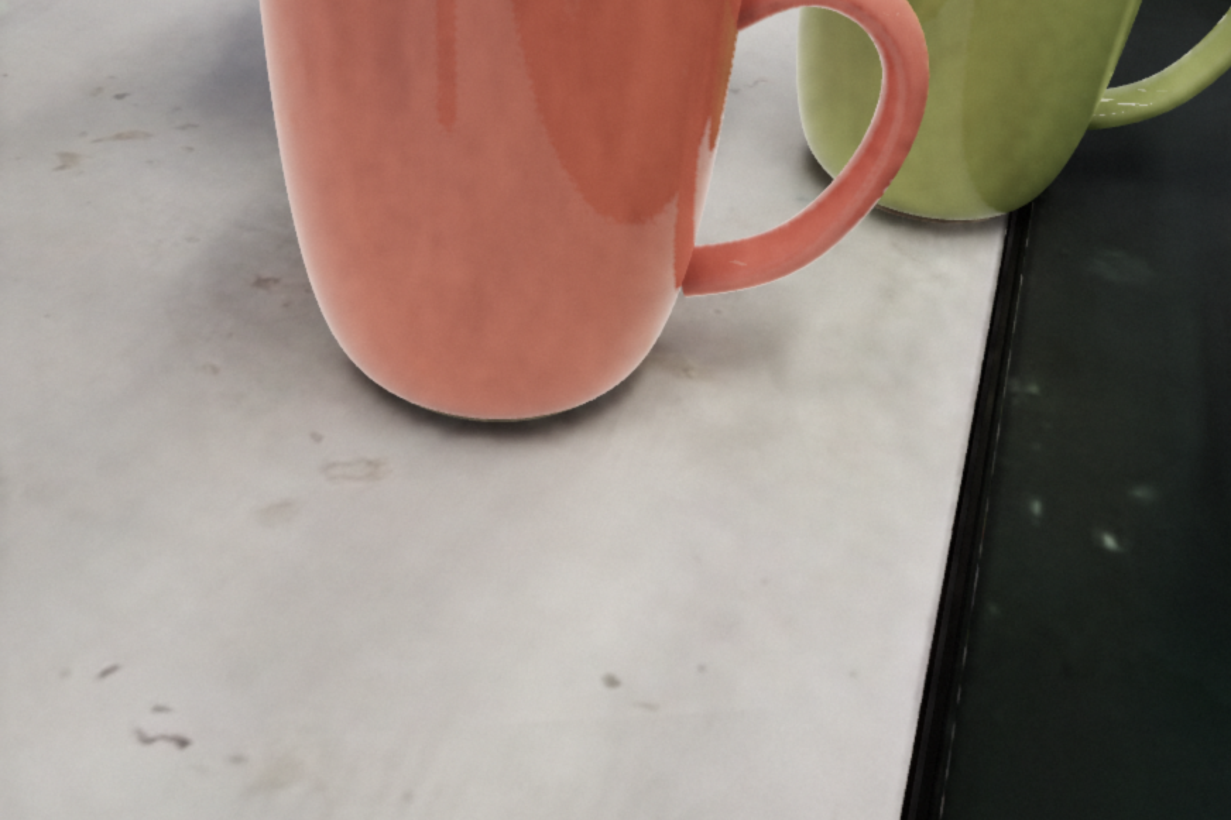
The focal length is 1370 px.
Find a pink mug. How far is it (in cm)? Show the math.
Position in the image: (538, 260)
Endpoints: (276, 131), (917, 131)
Size in the image = 917 - 276 = 641 px
True size ≈ 11.0 cm
Distance from the camera = focal length · true size / size in the image = 1370 · 11.0 / 641 = 23.5 cm
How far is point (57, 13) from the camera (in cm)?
37.5
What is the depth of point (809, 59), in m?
0.333
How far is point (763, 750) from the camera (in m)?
0.214
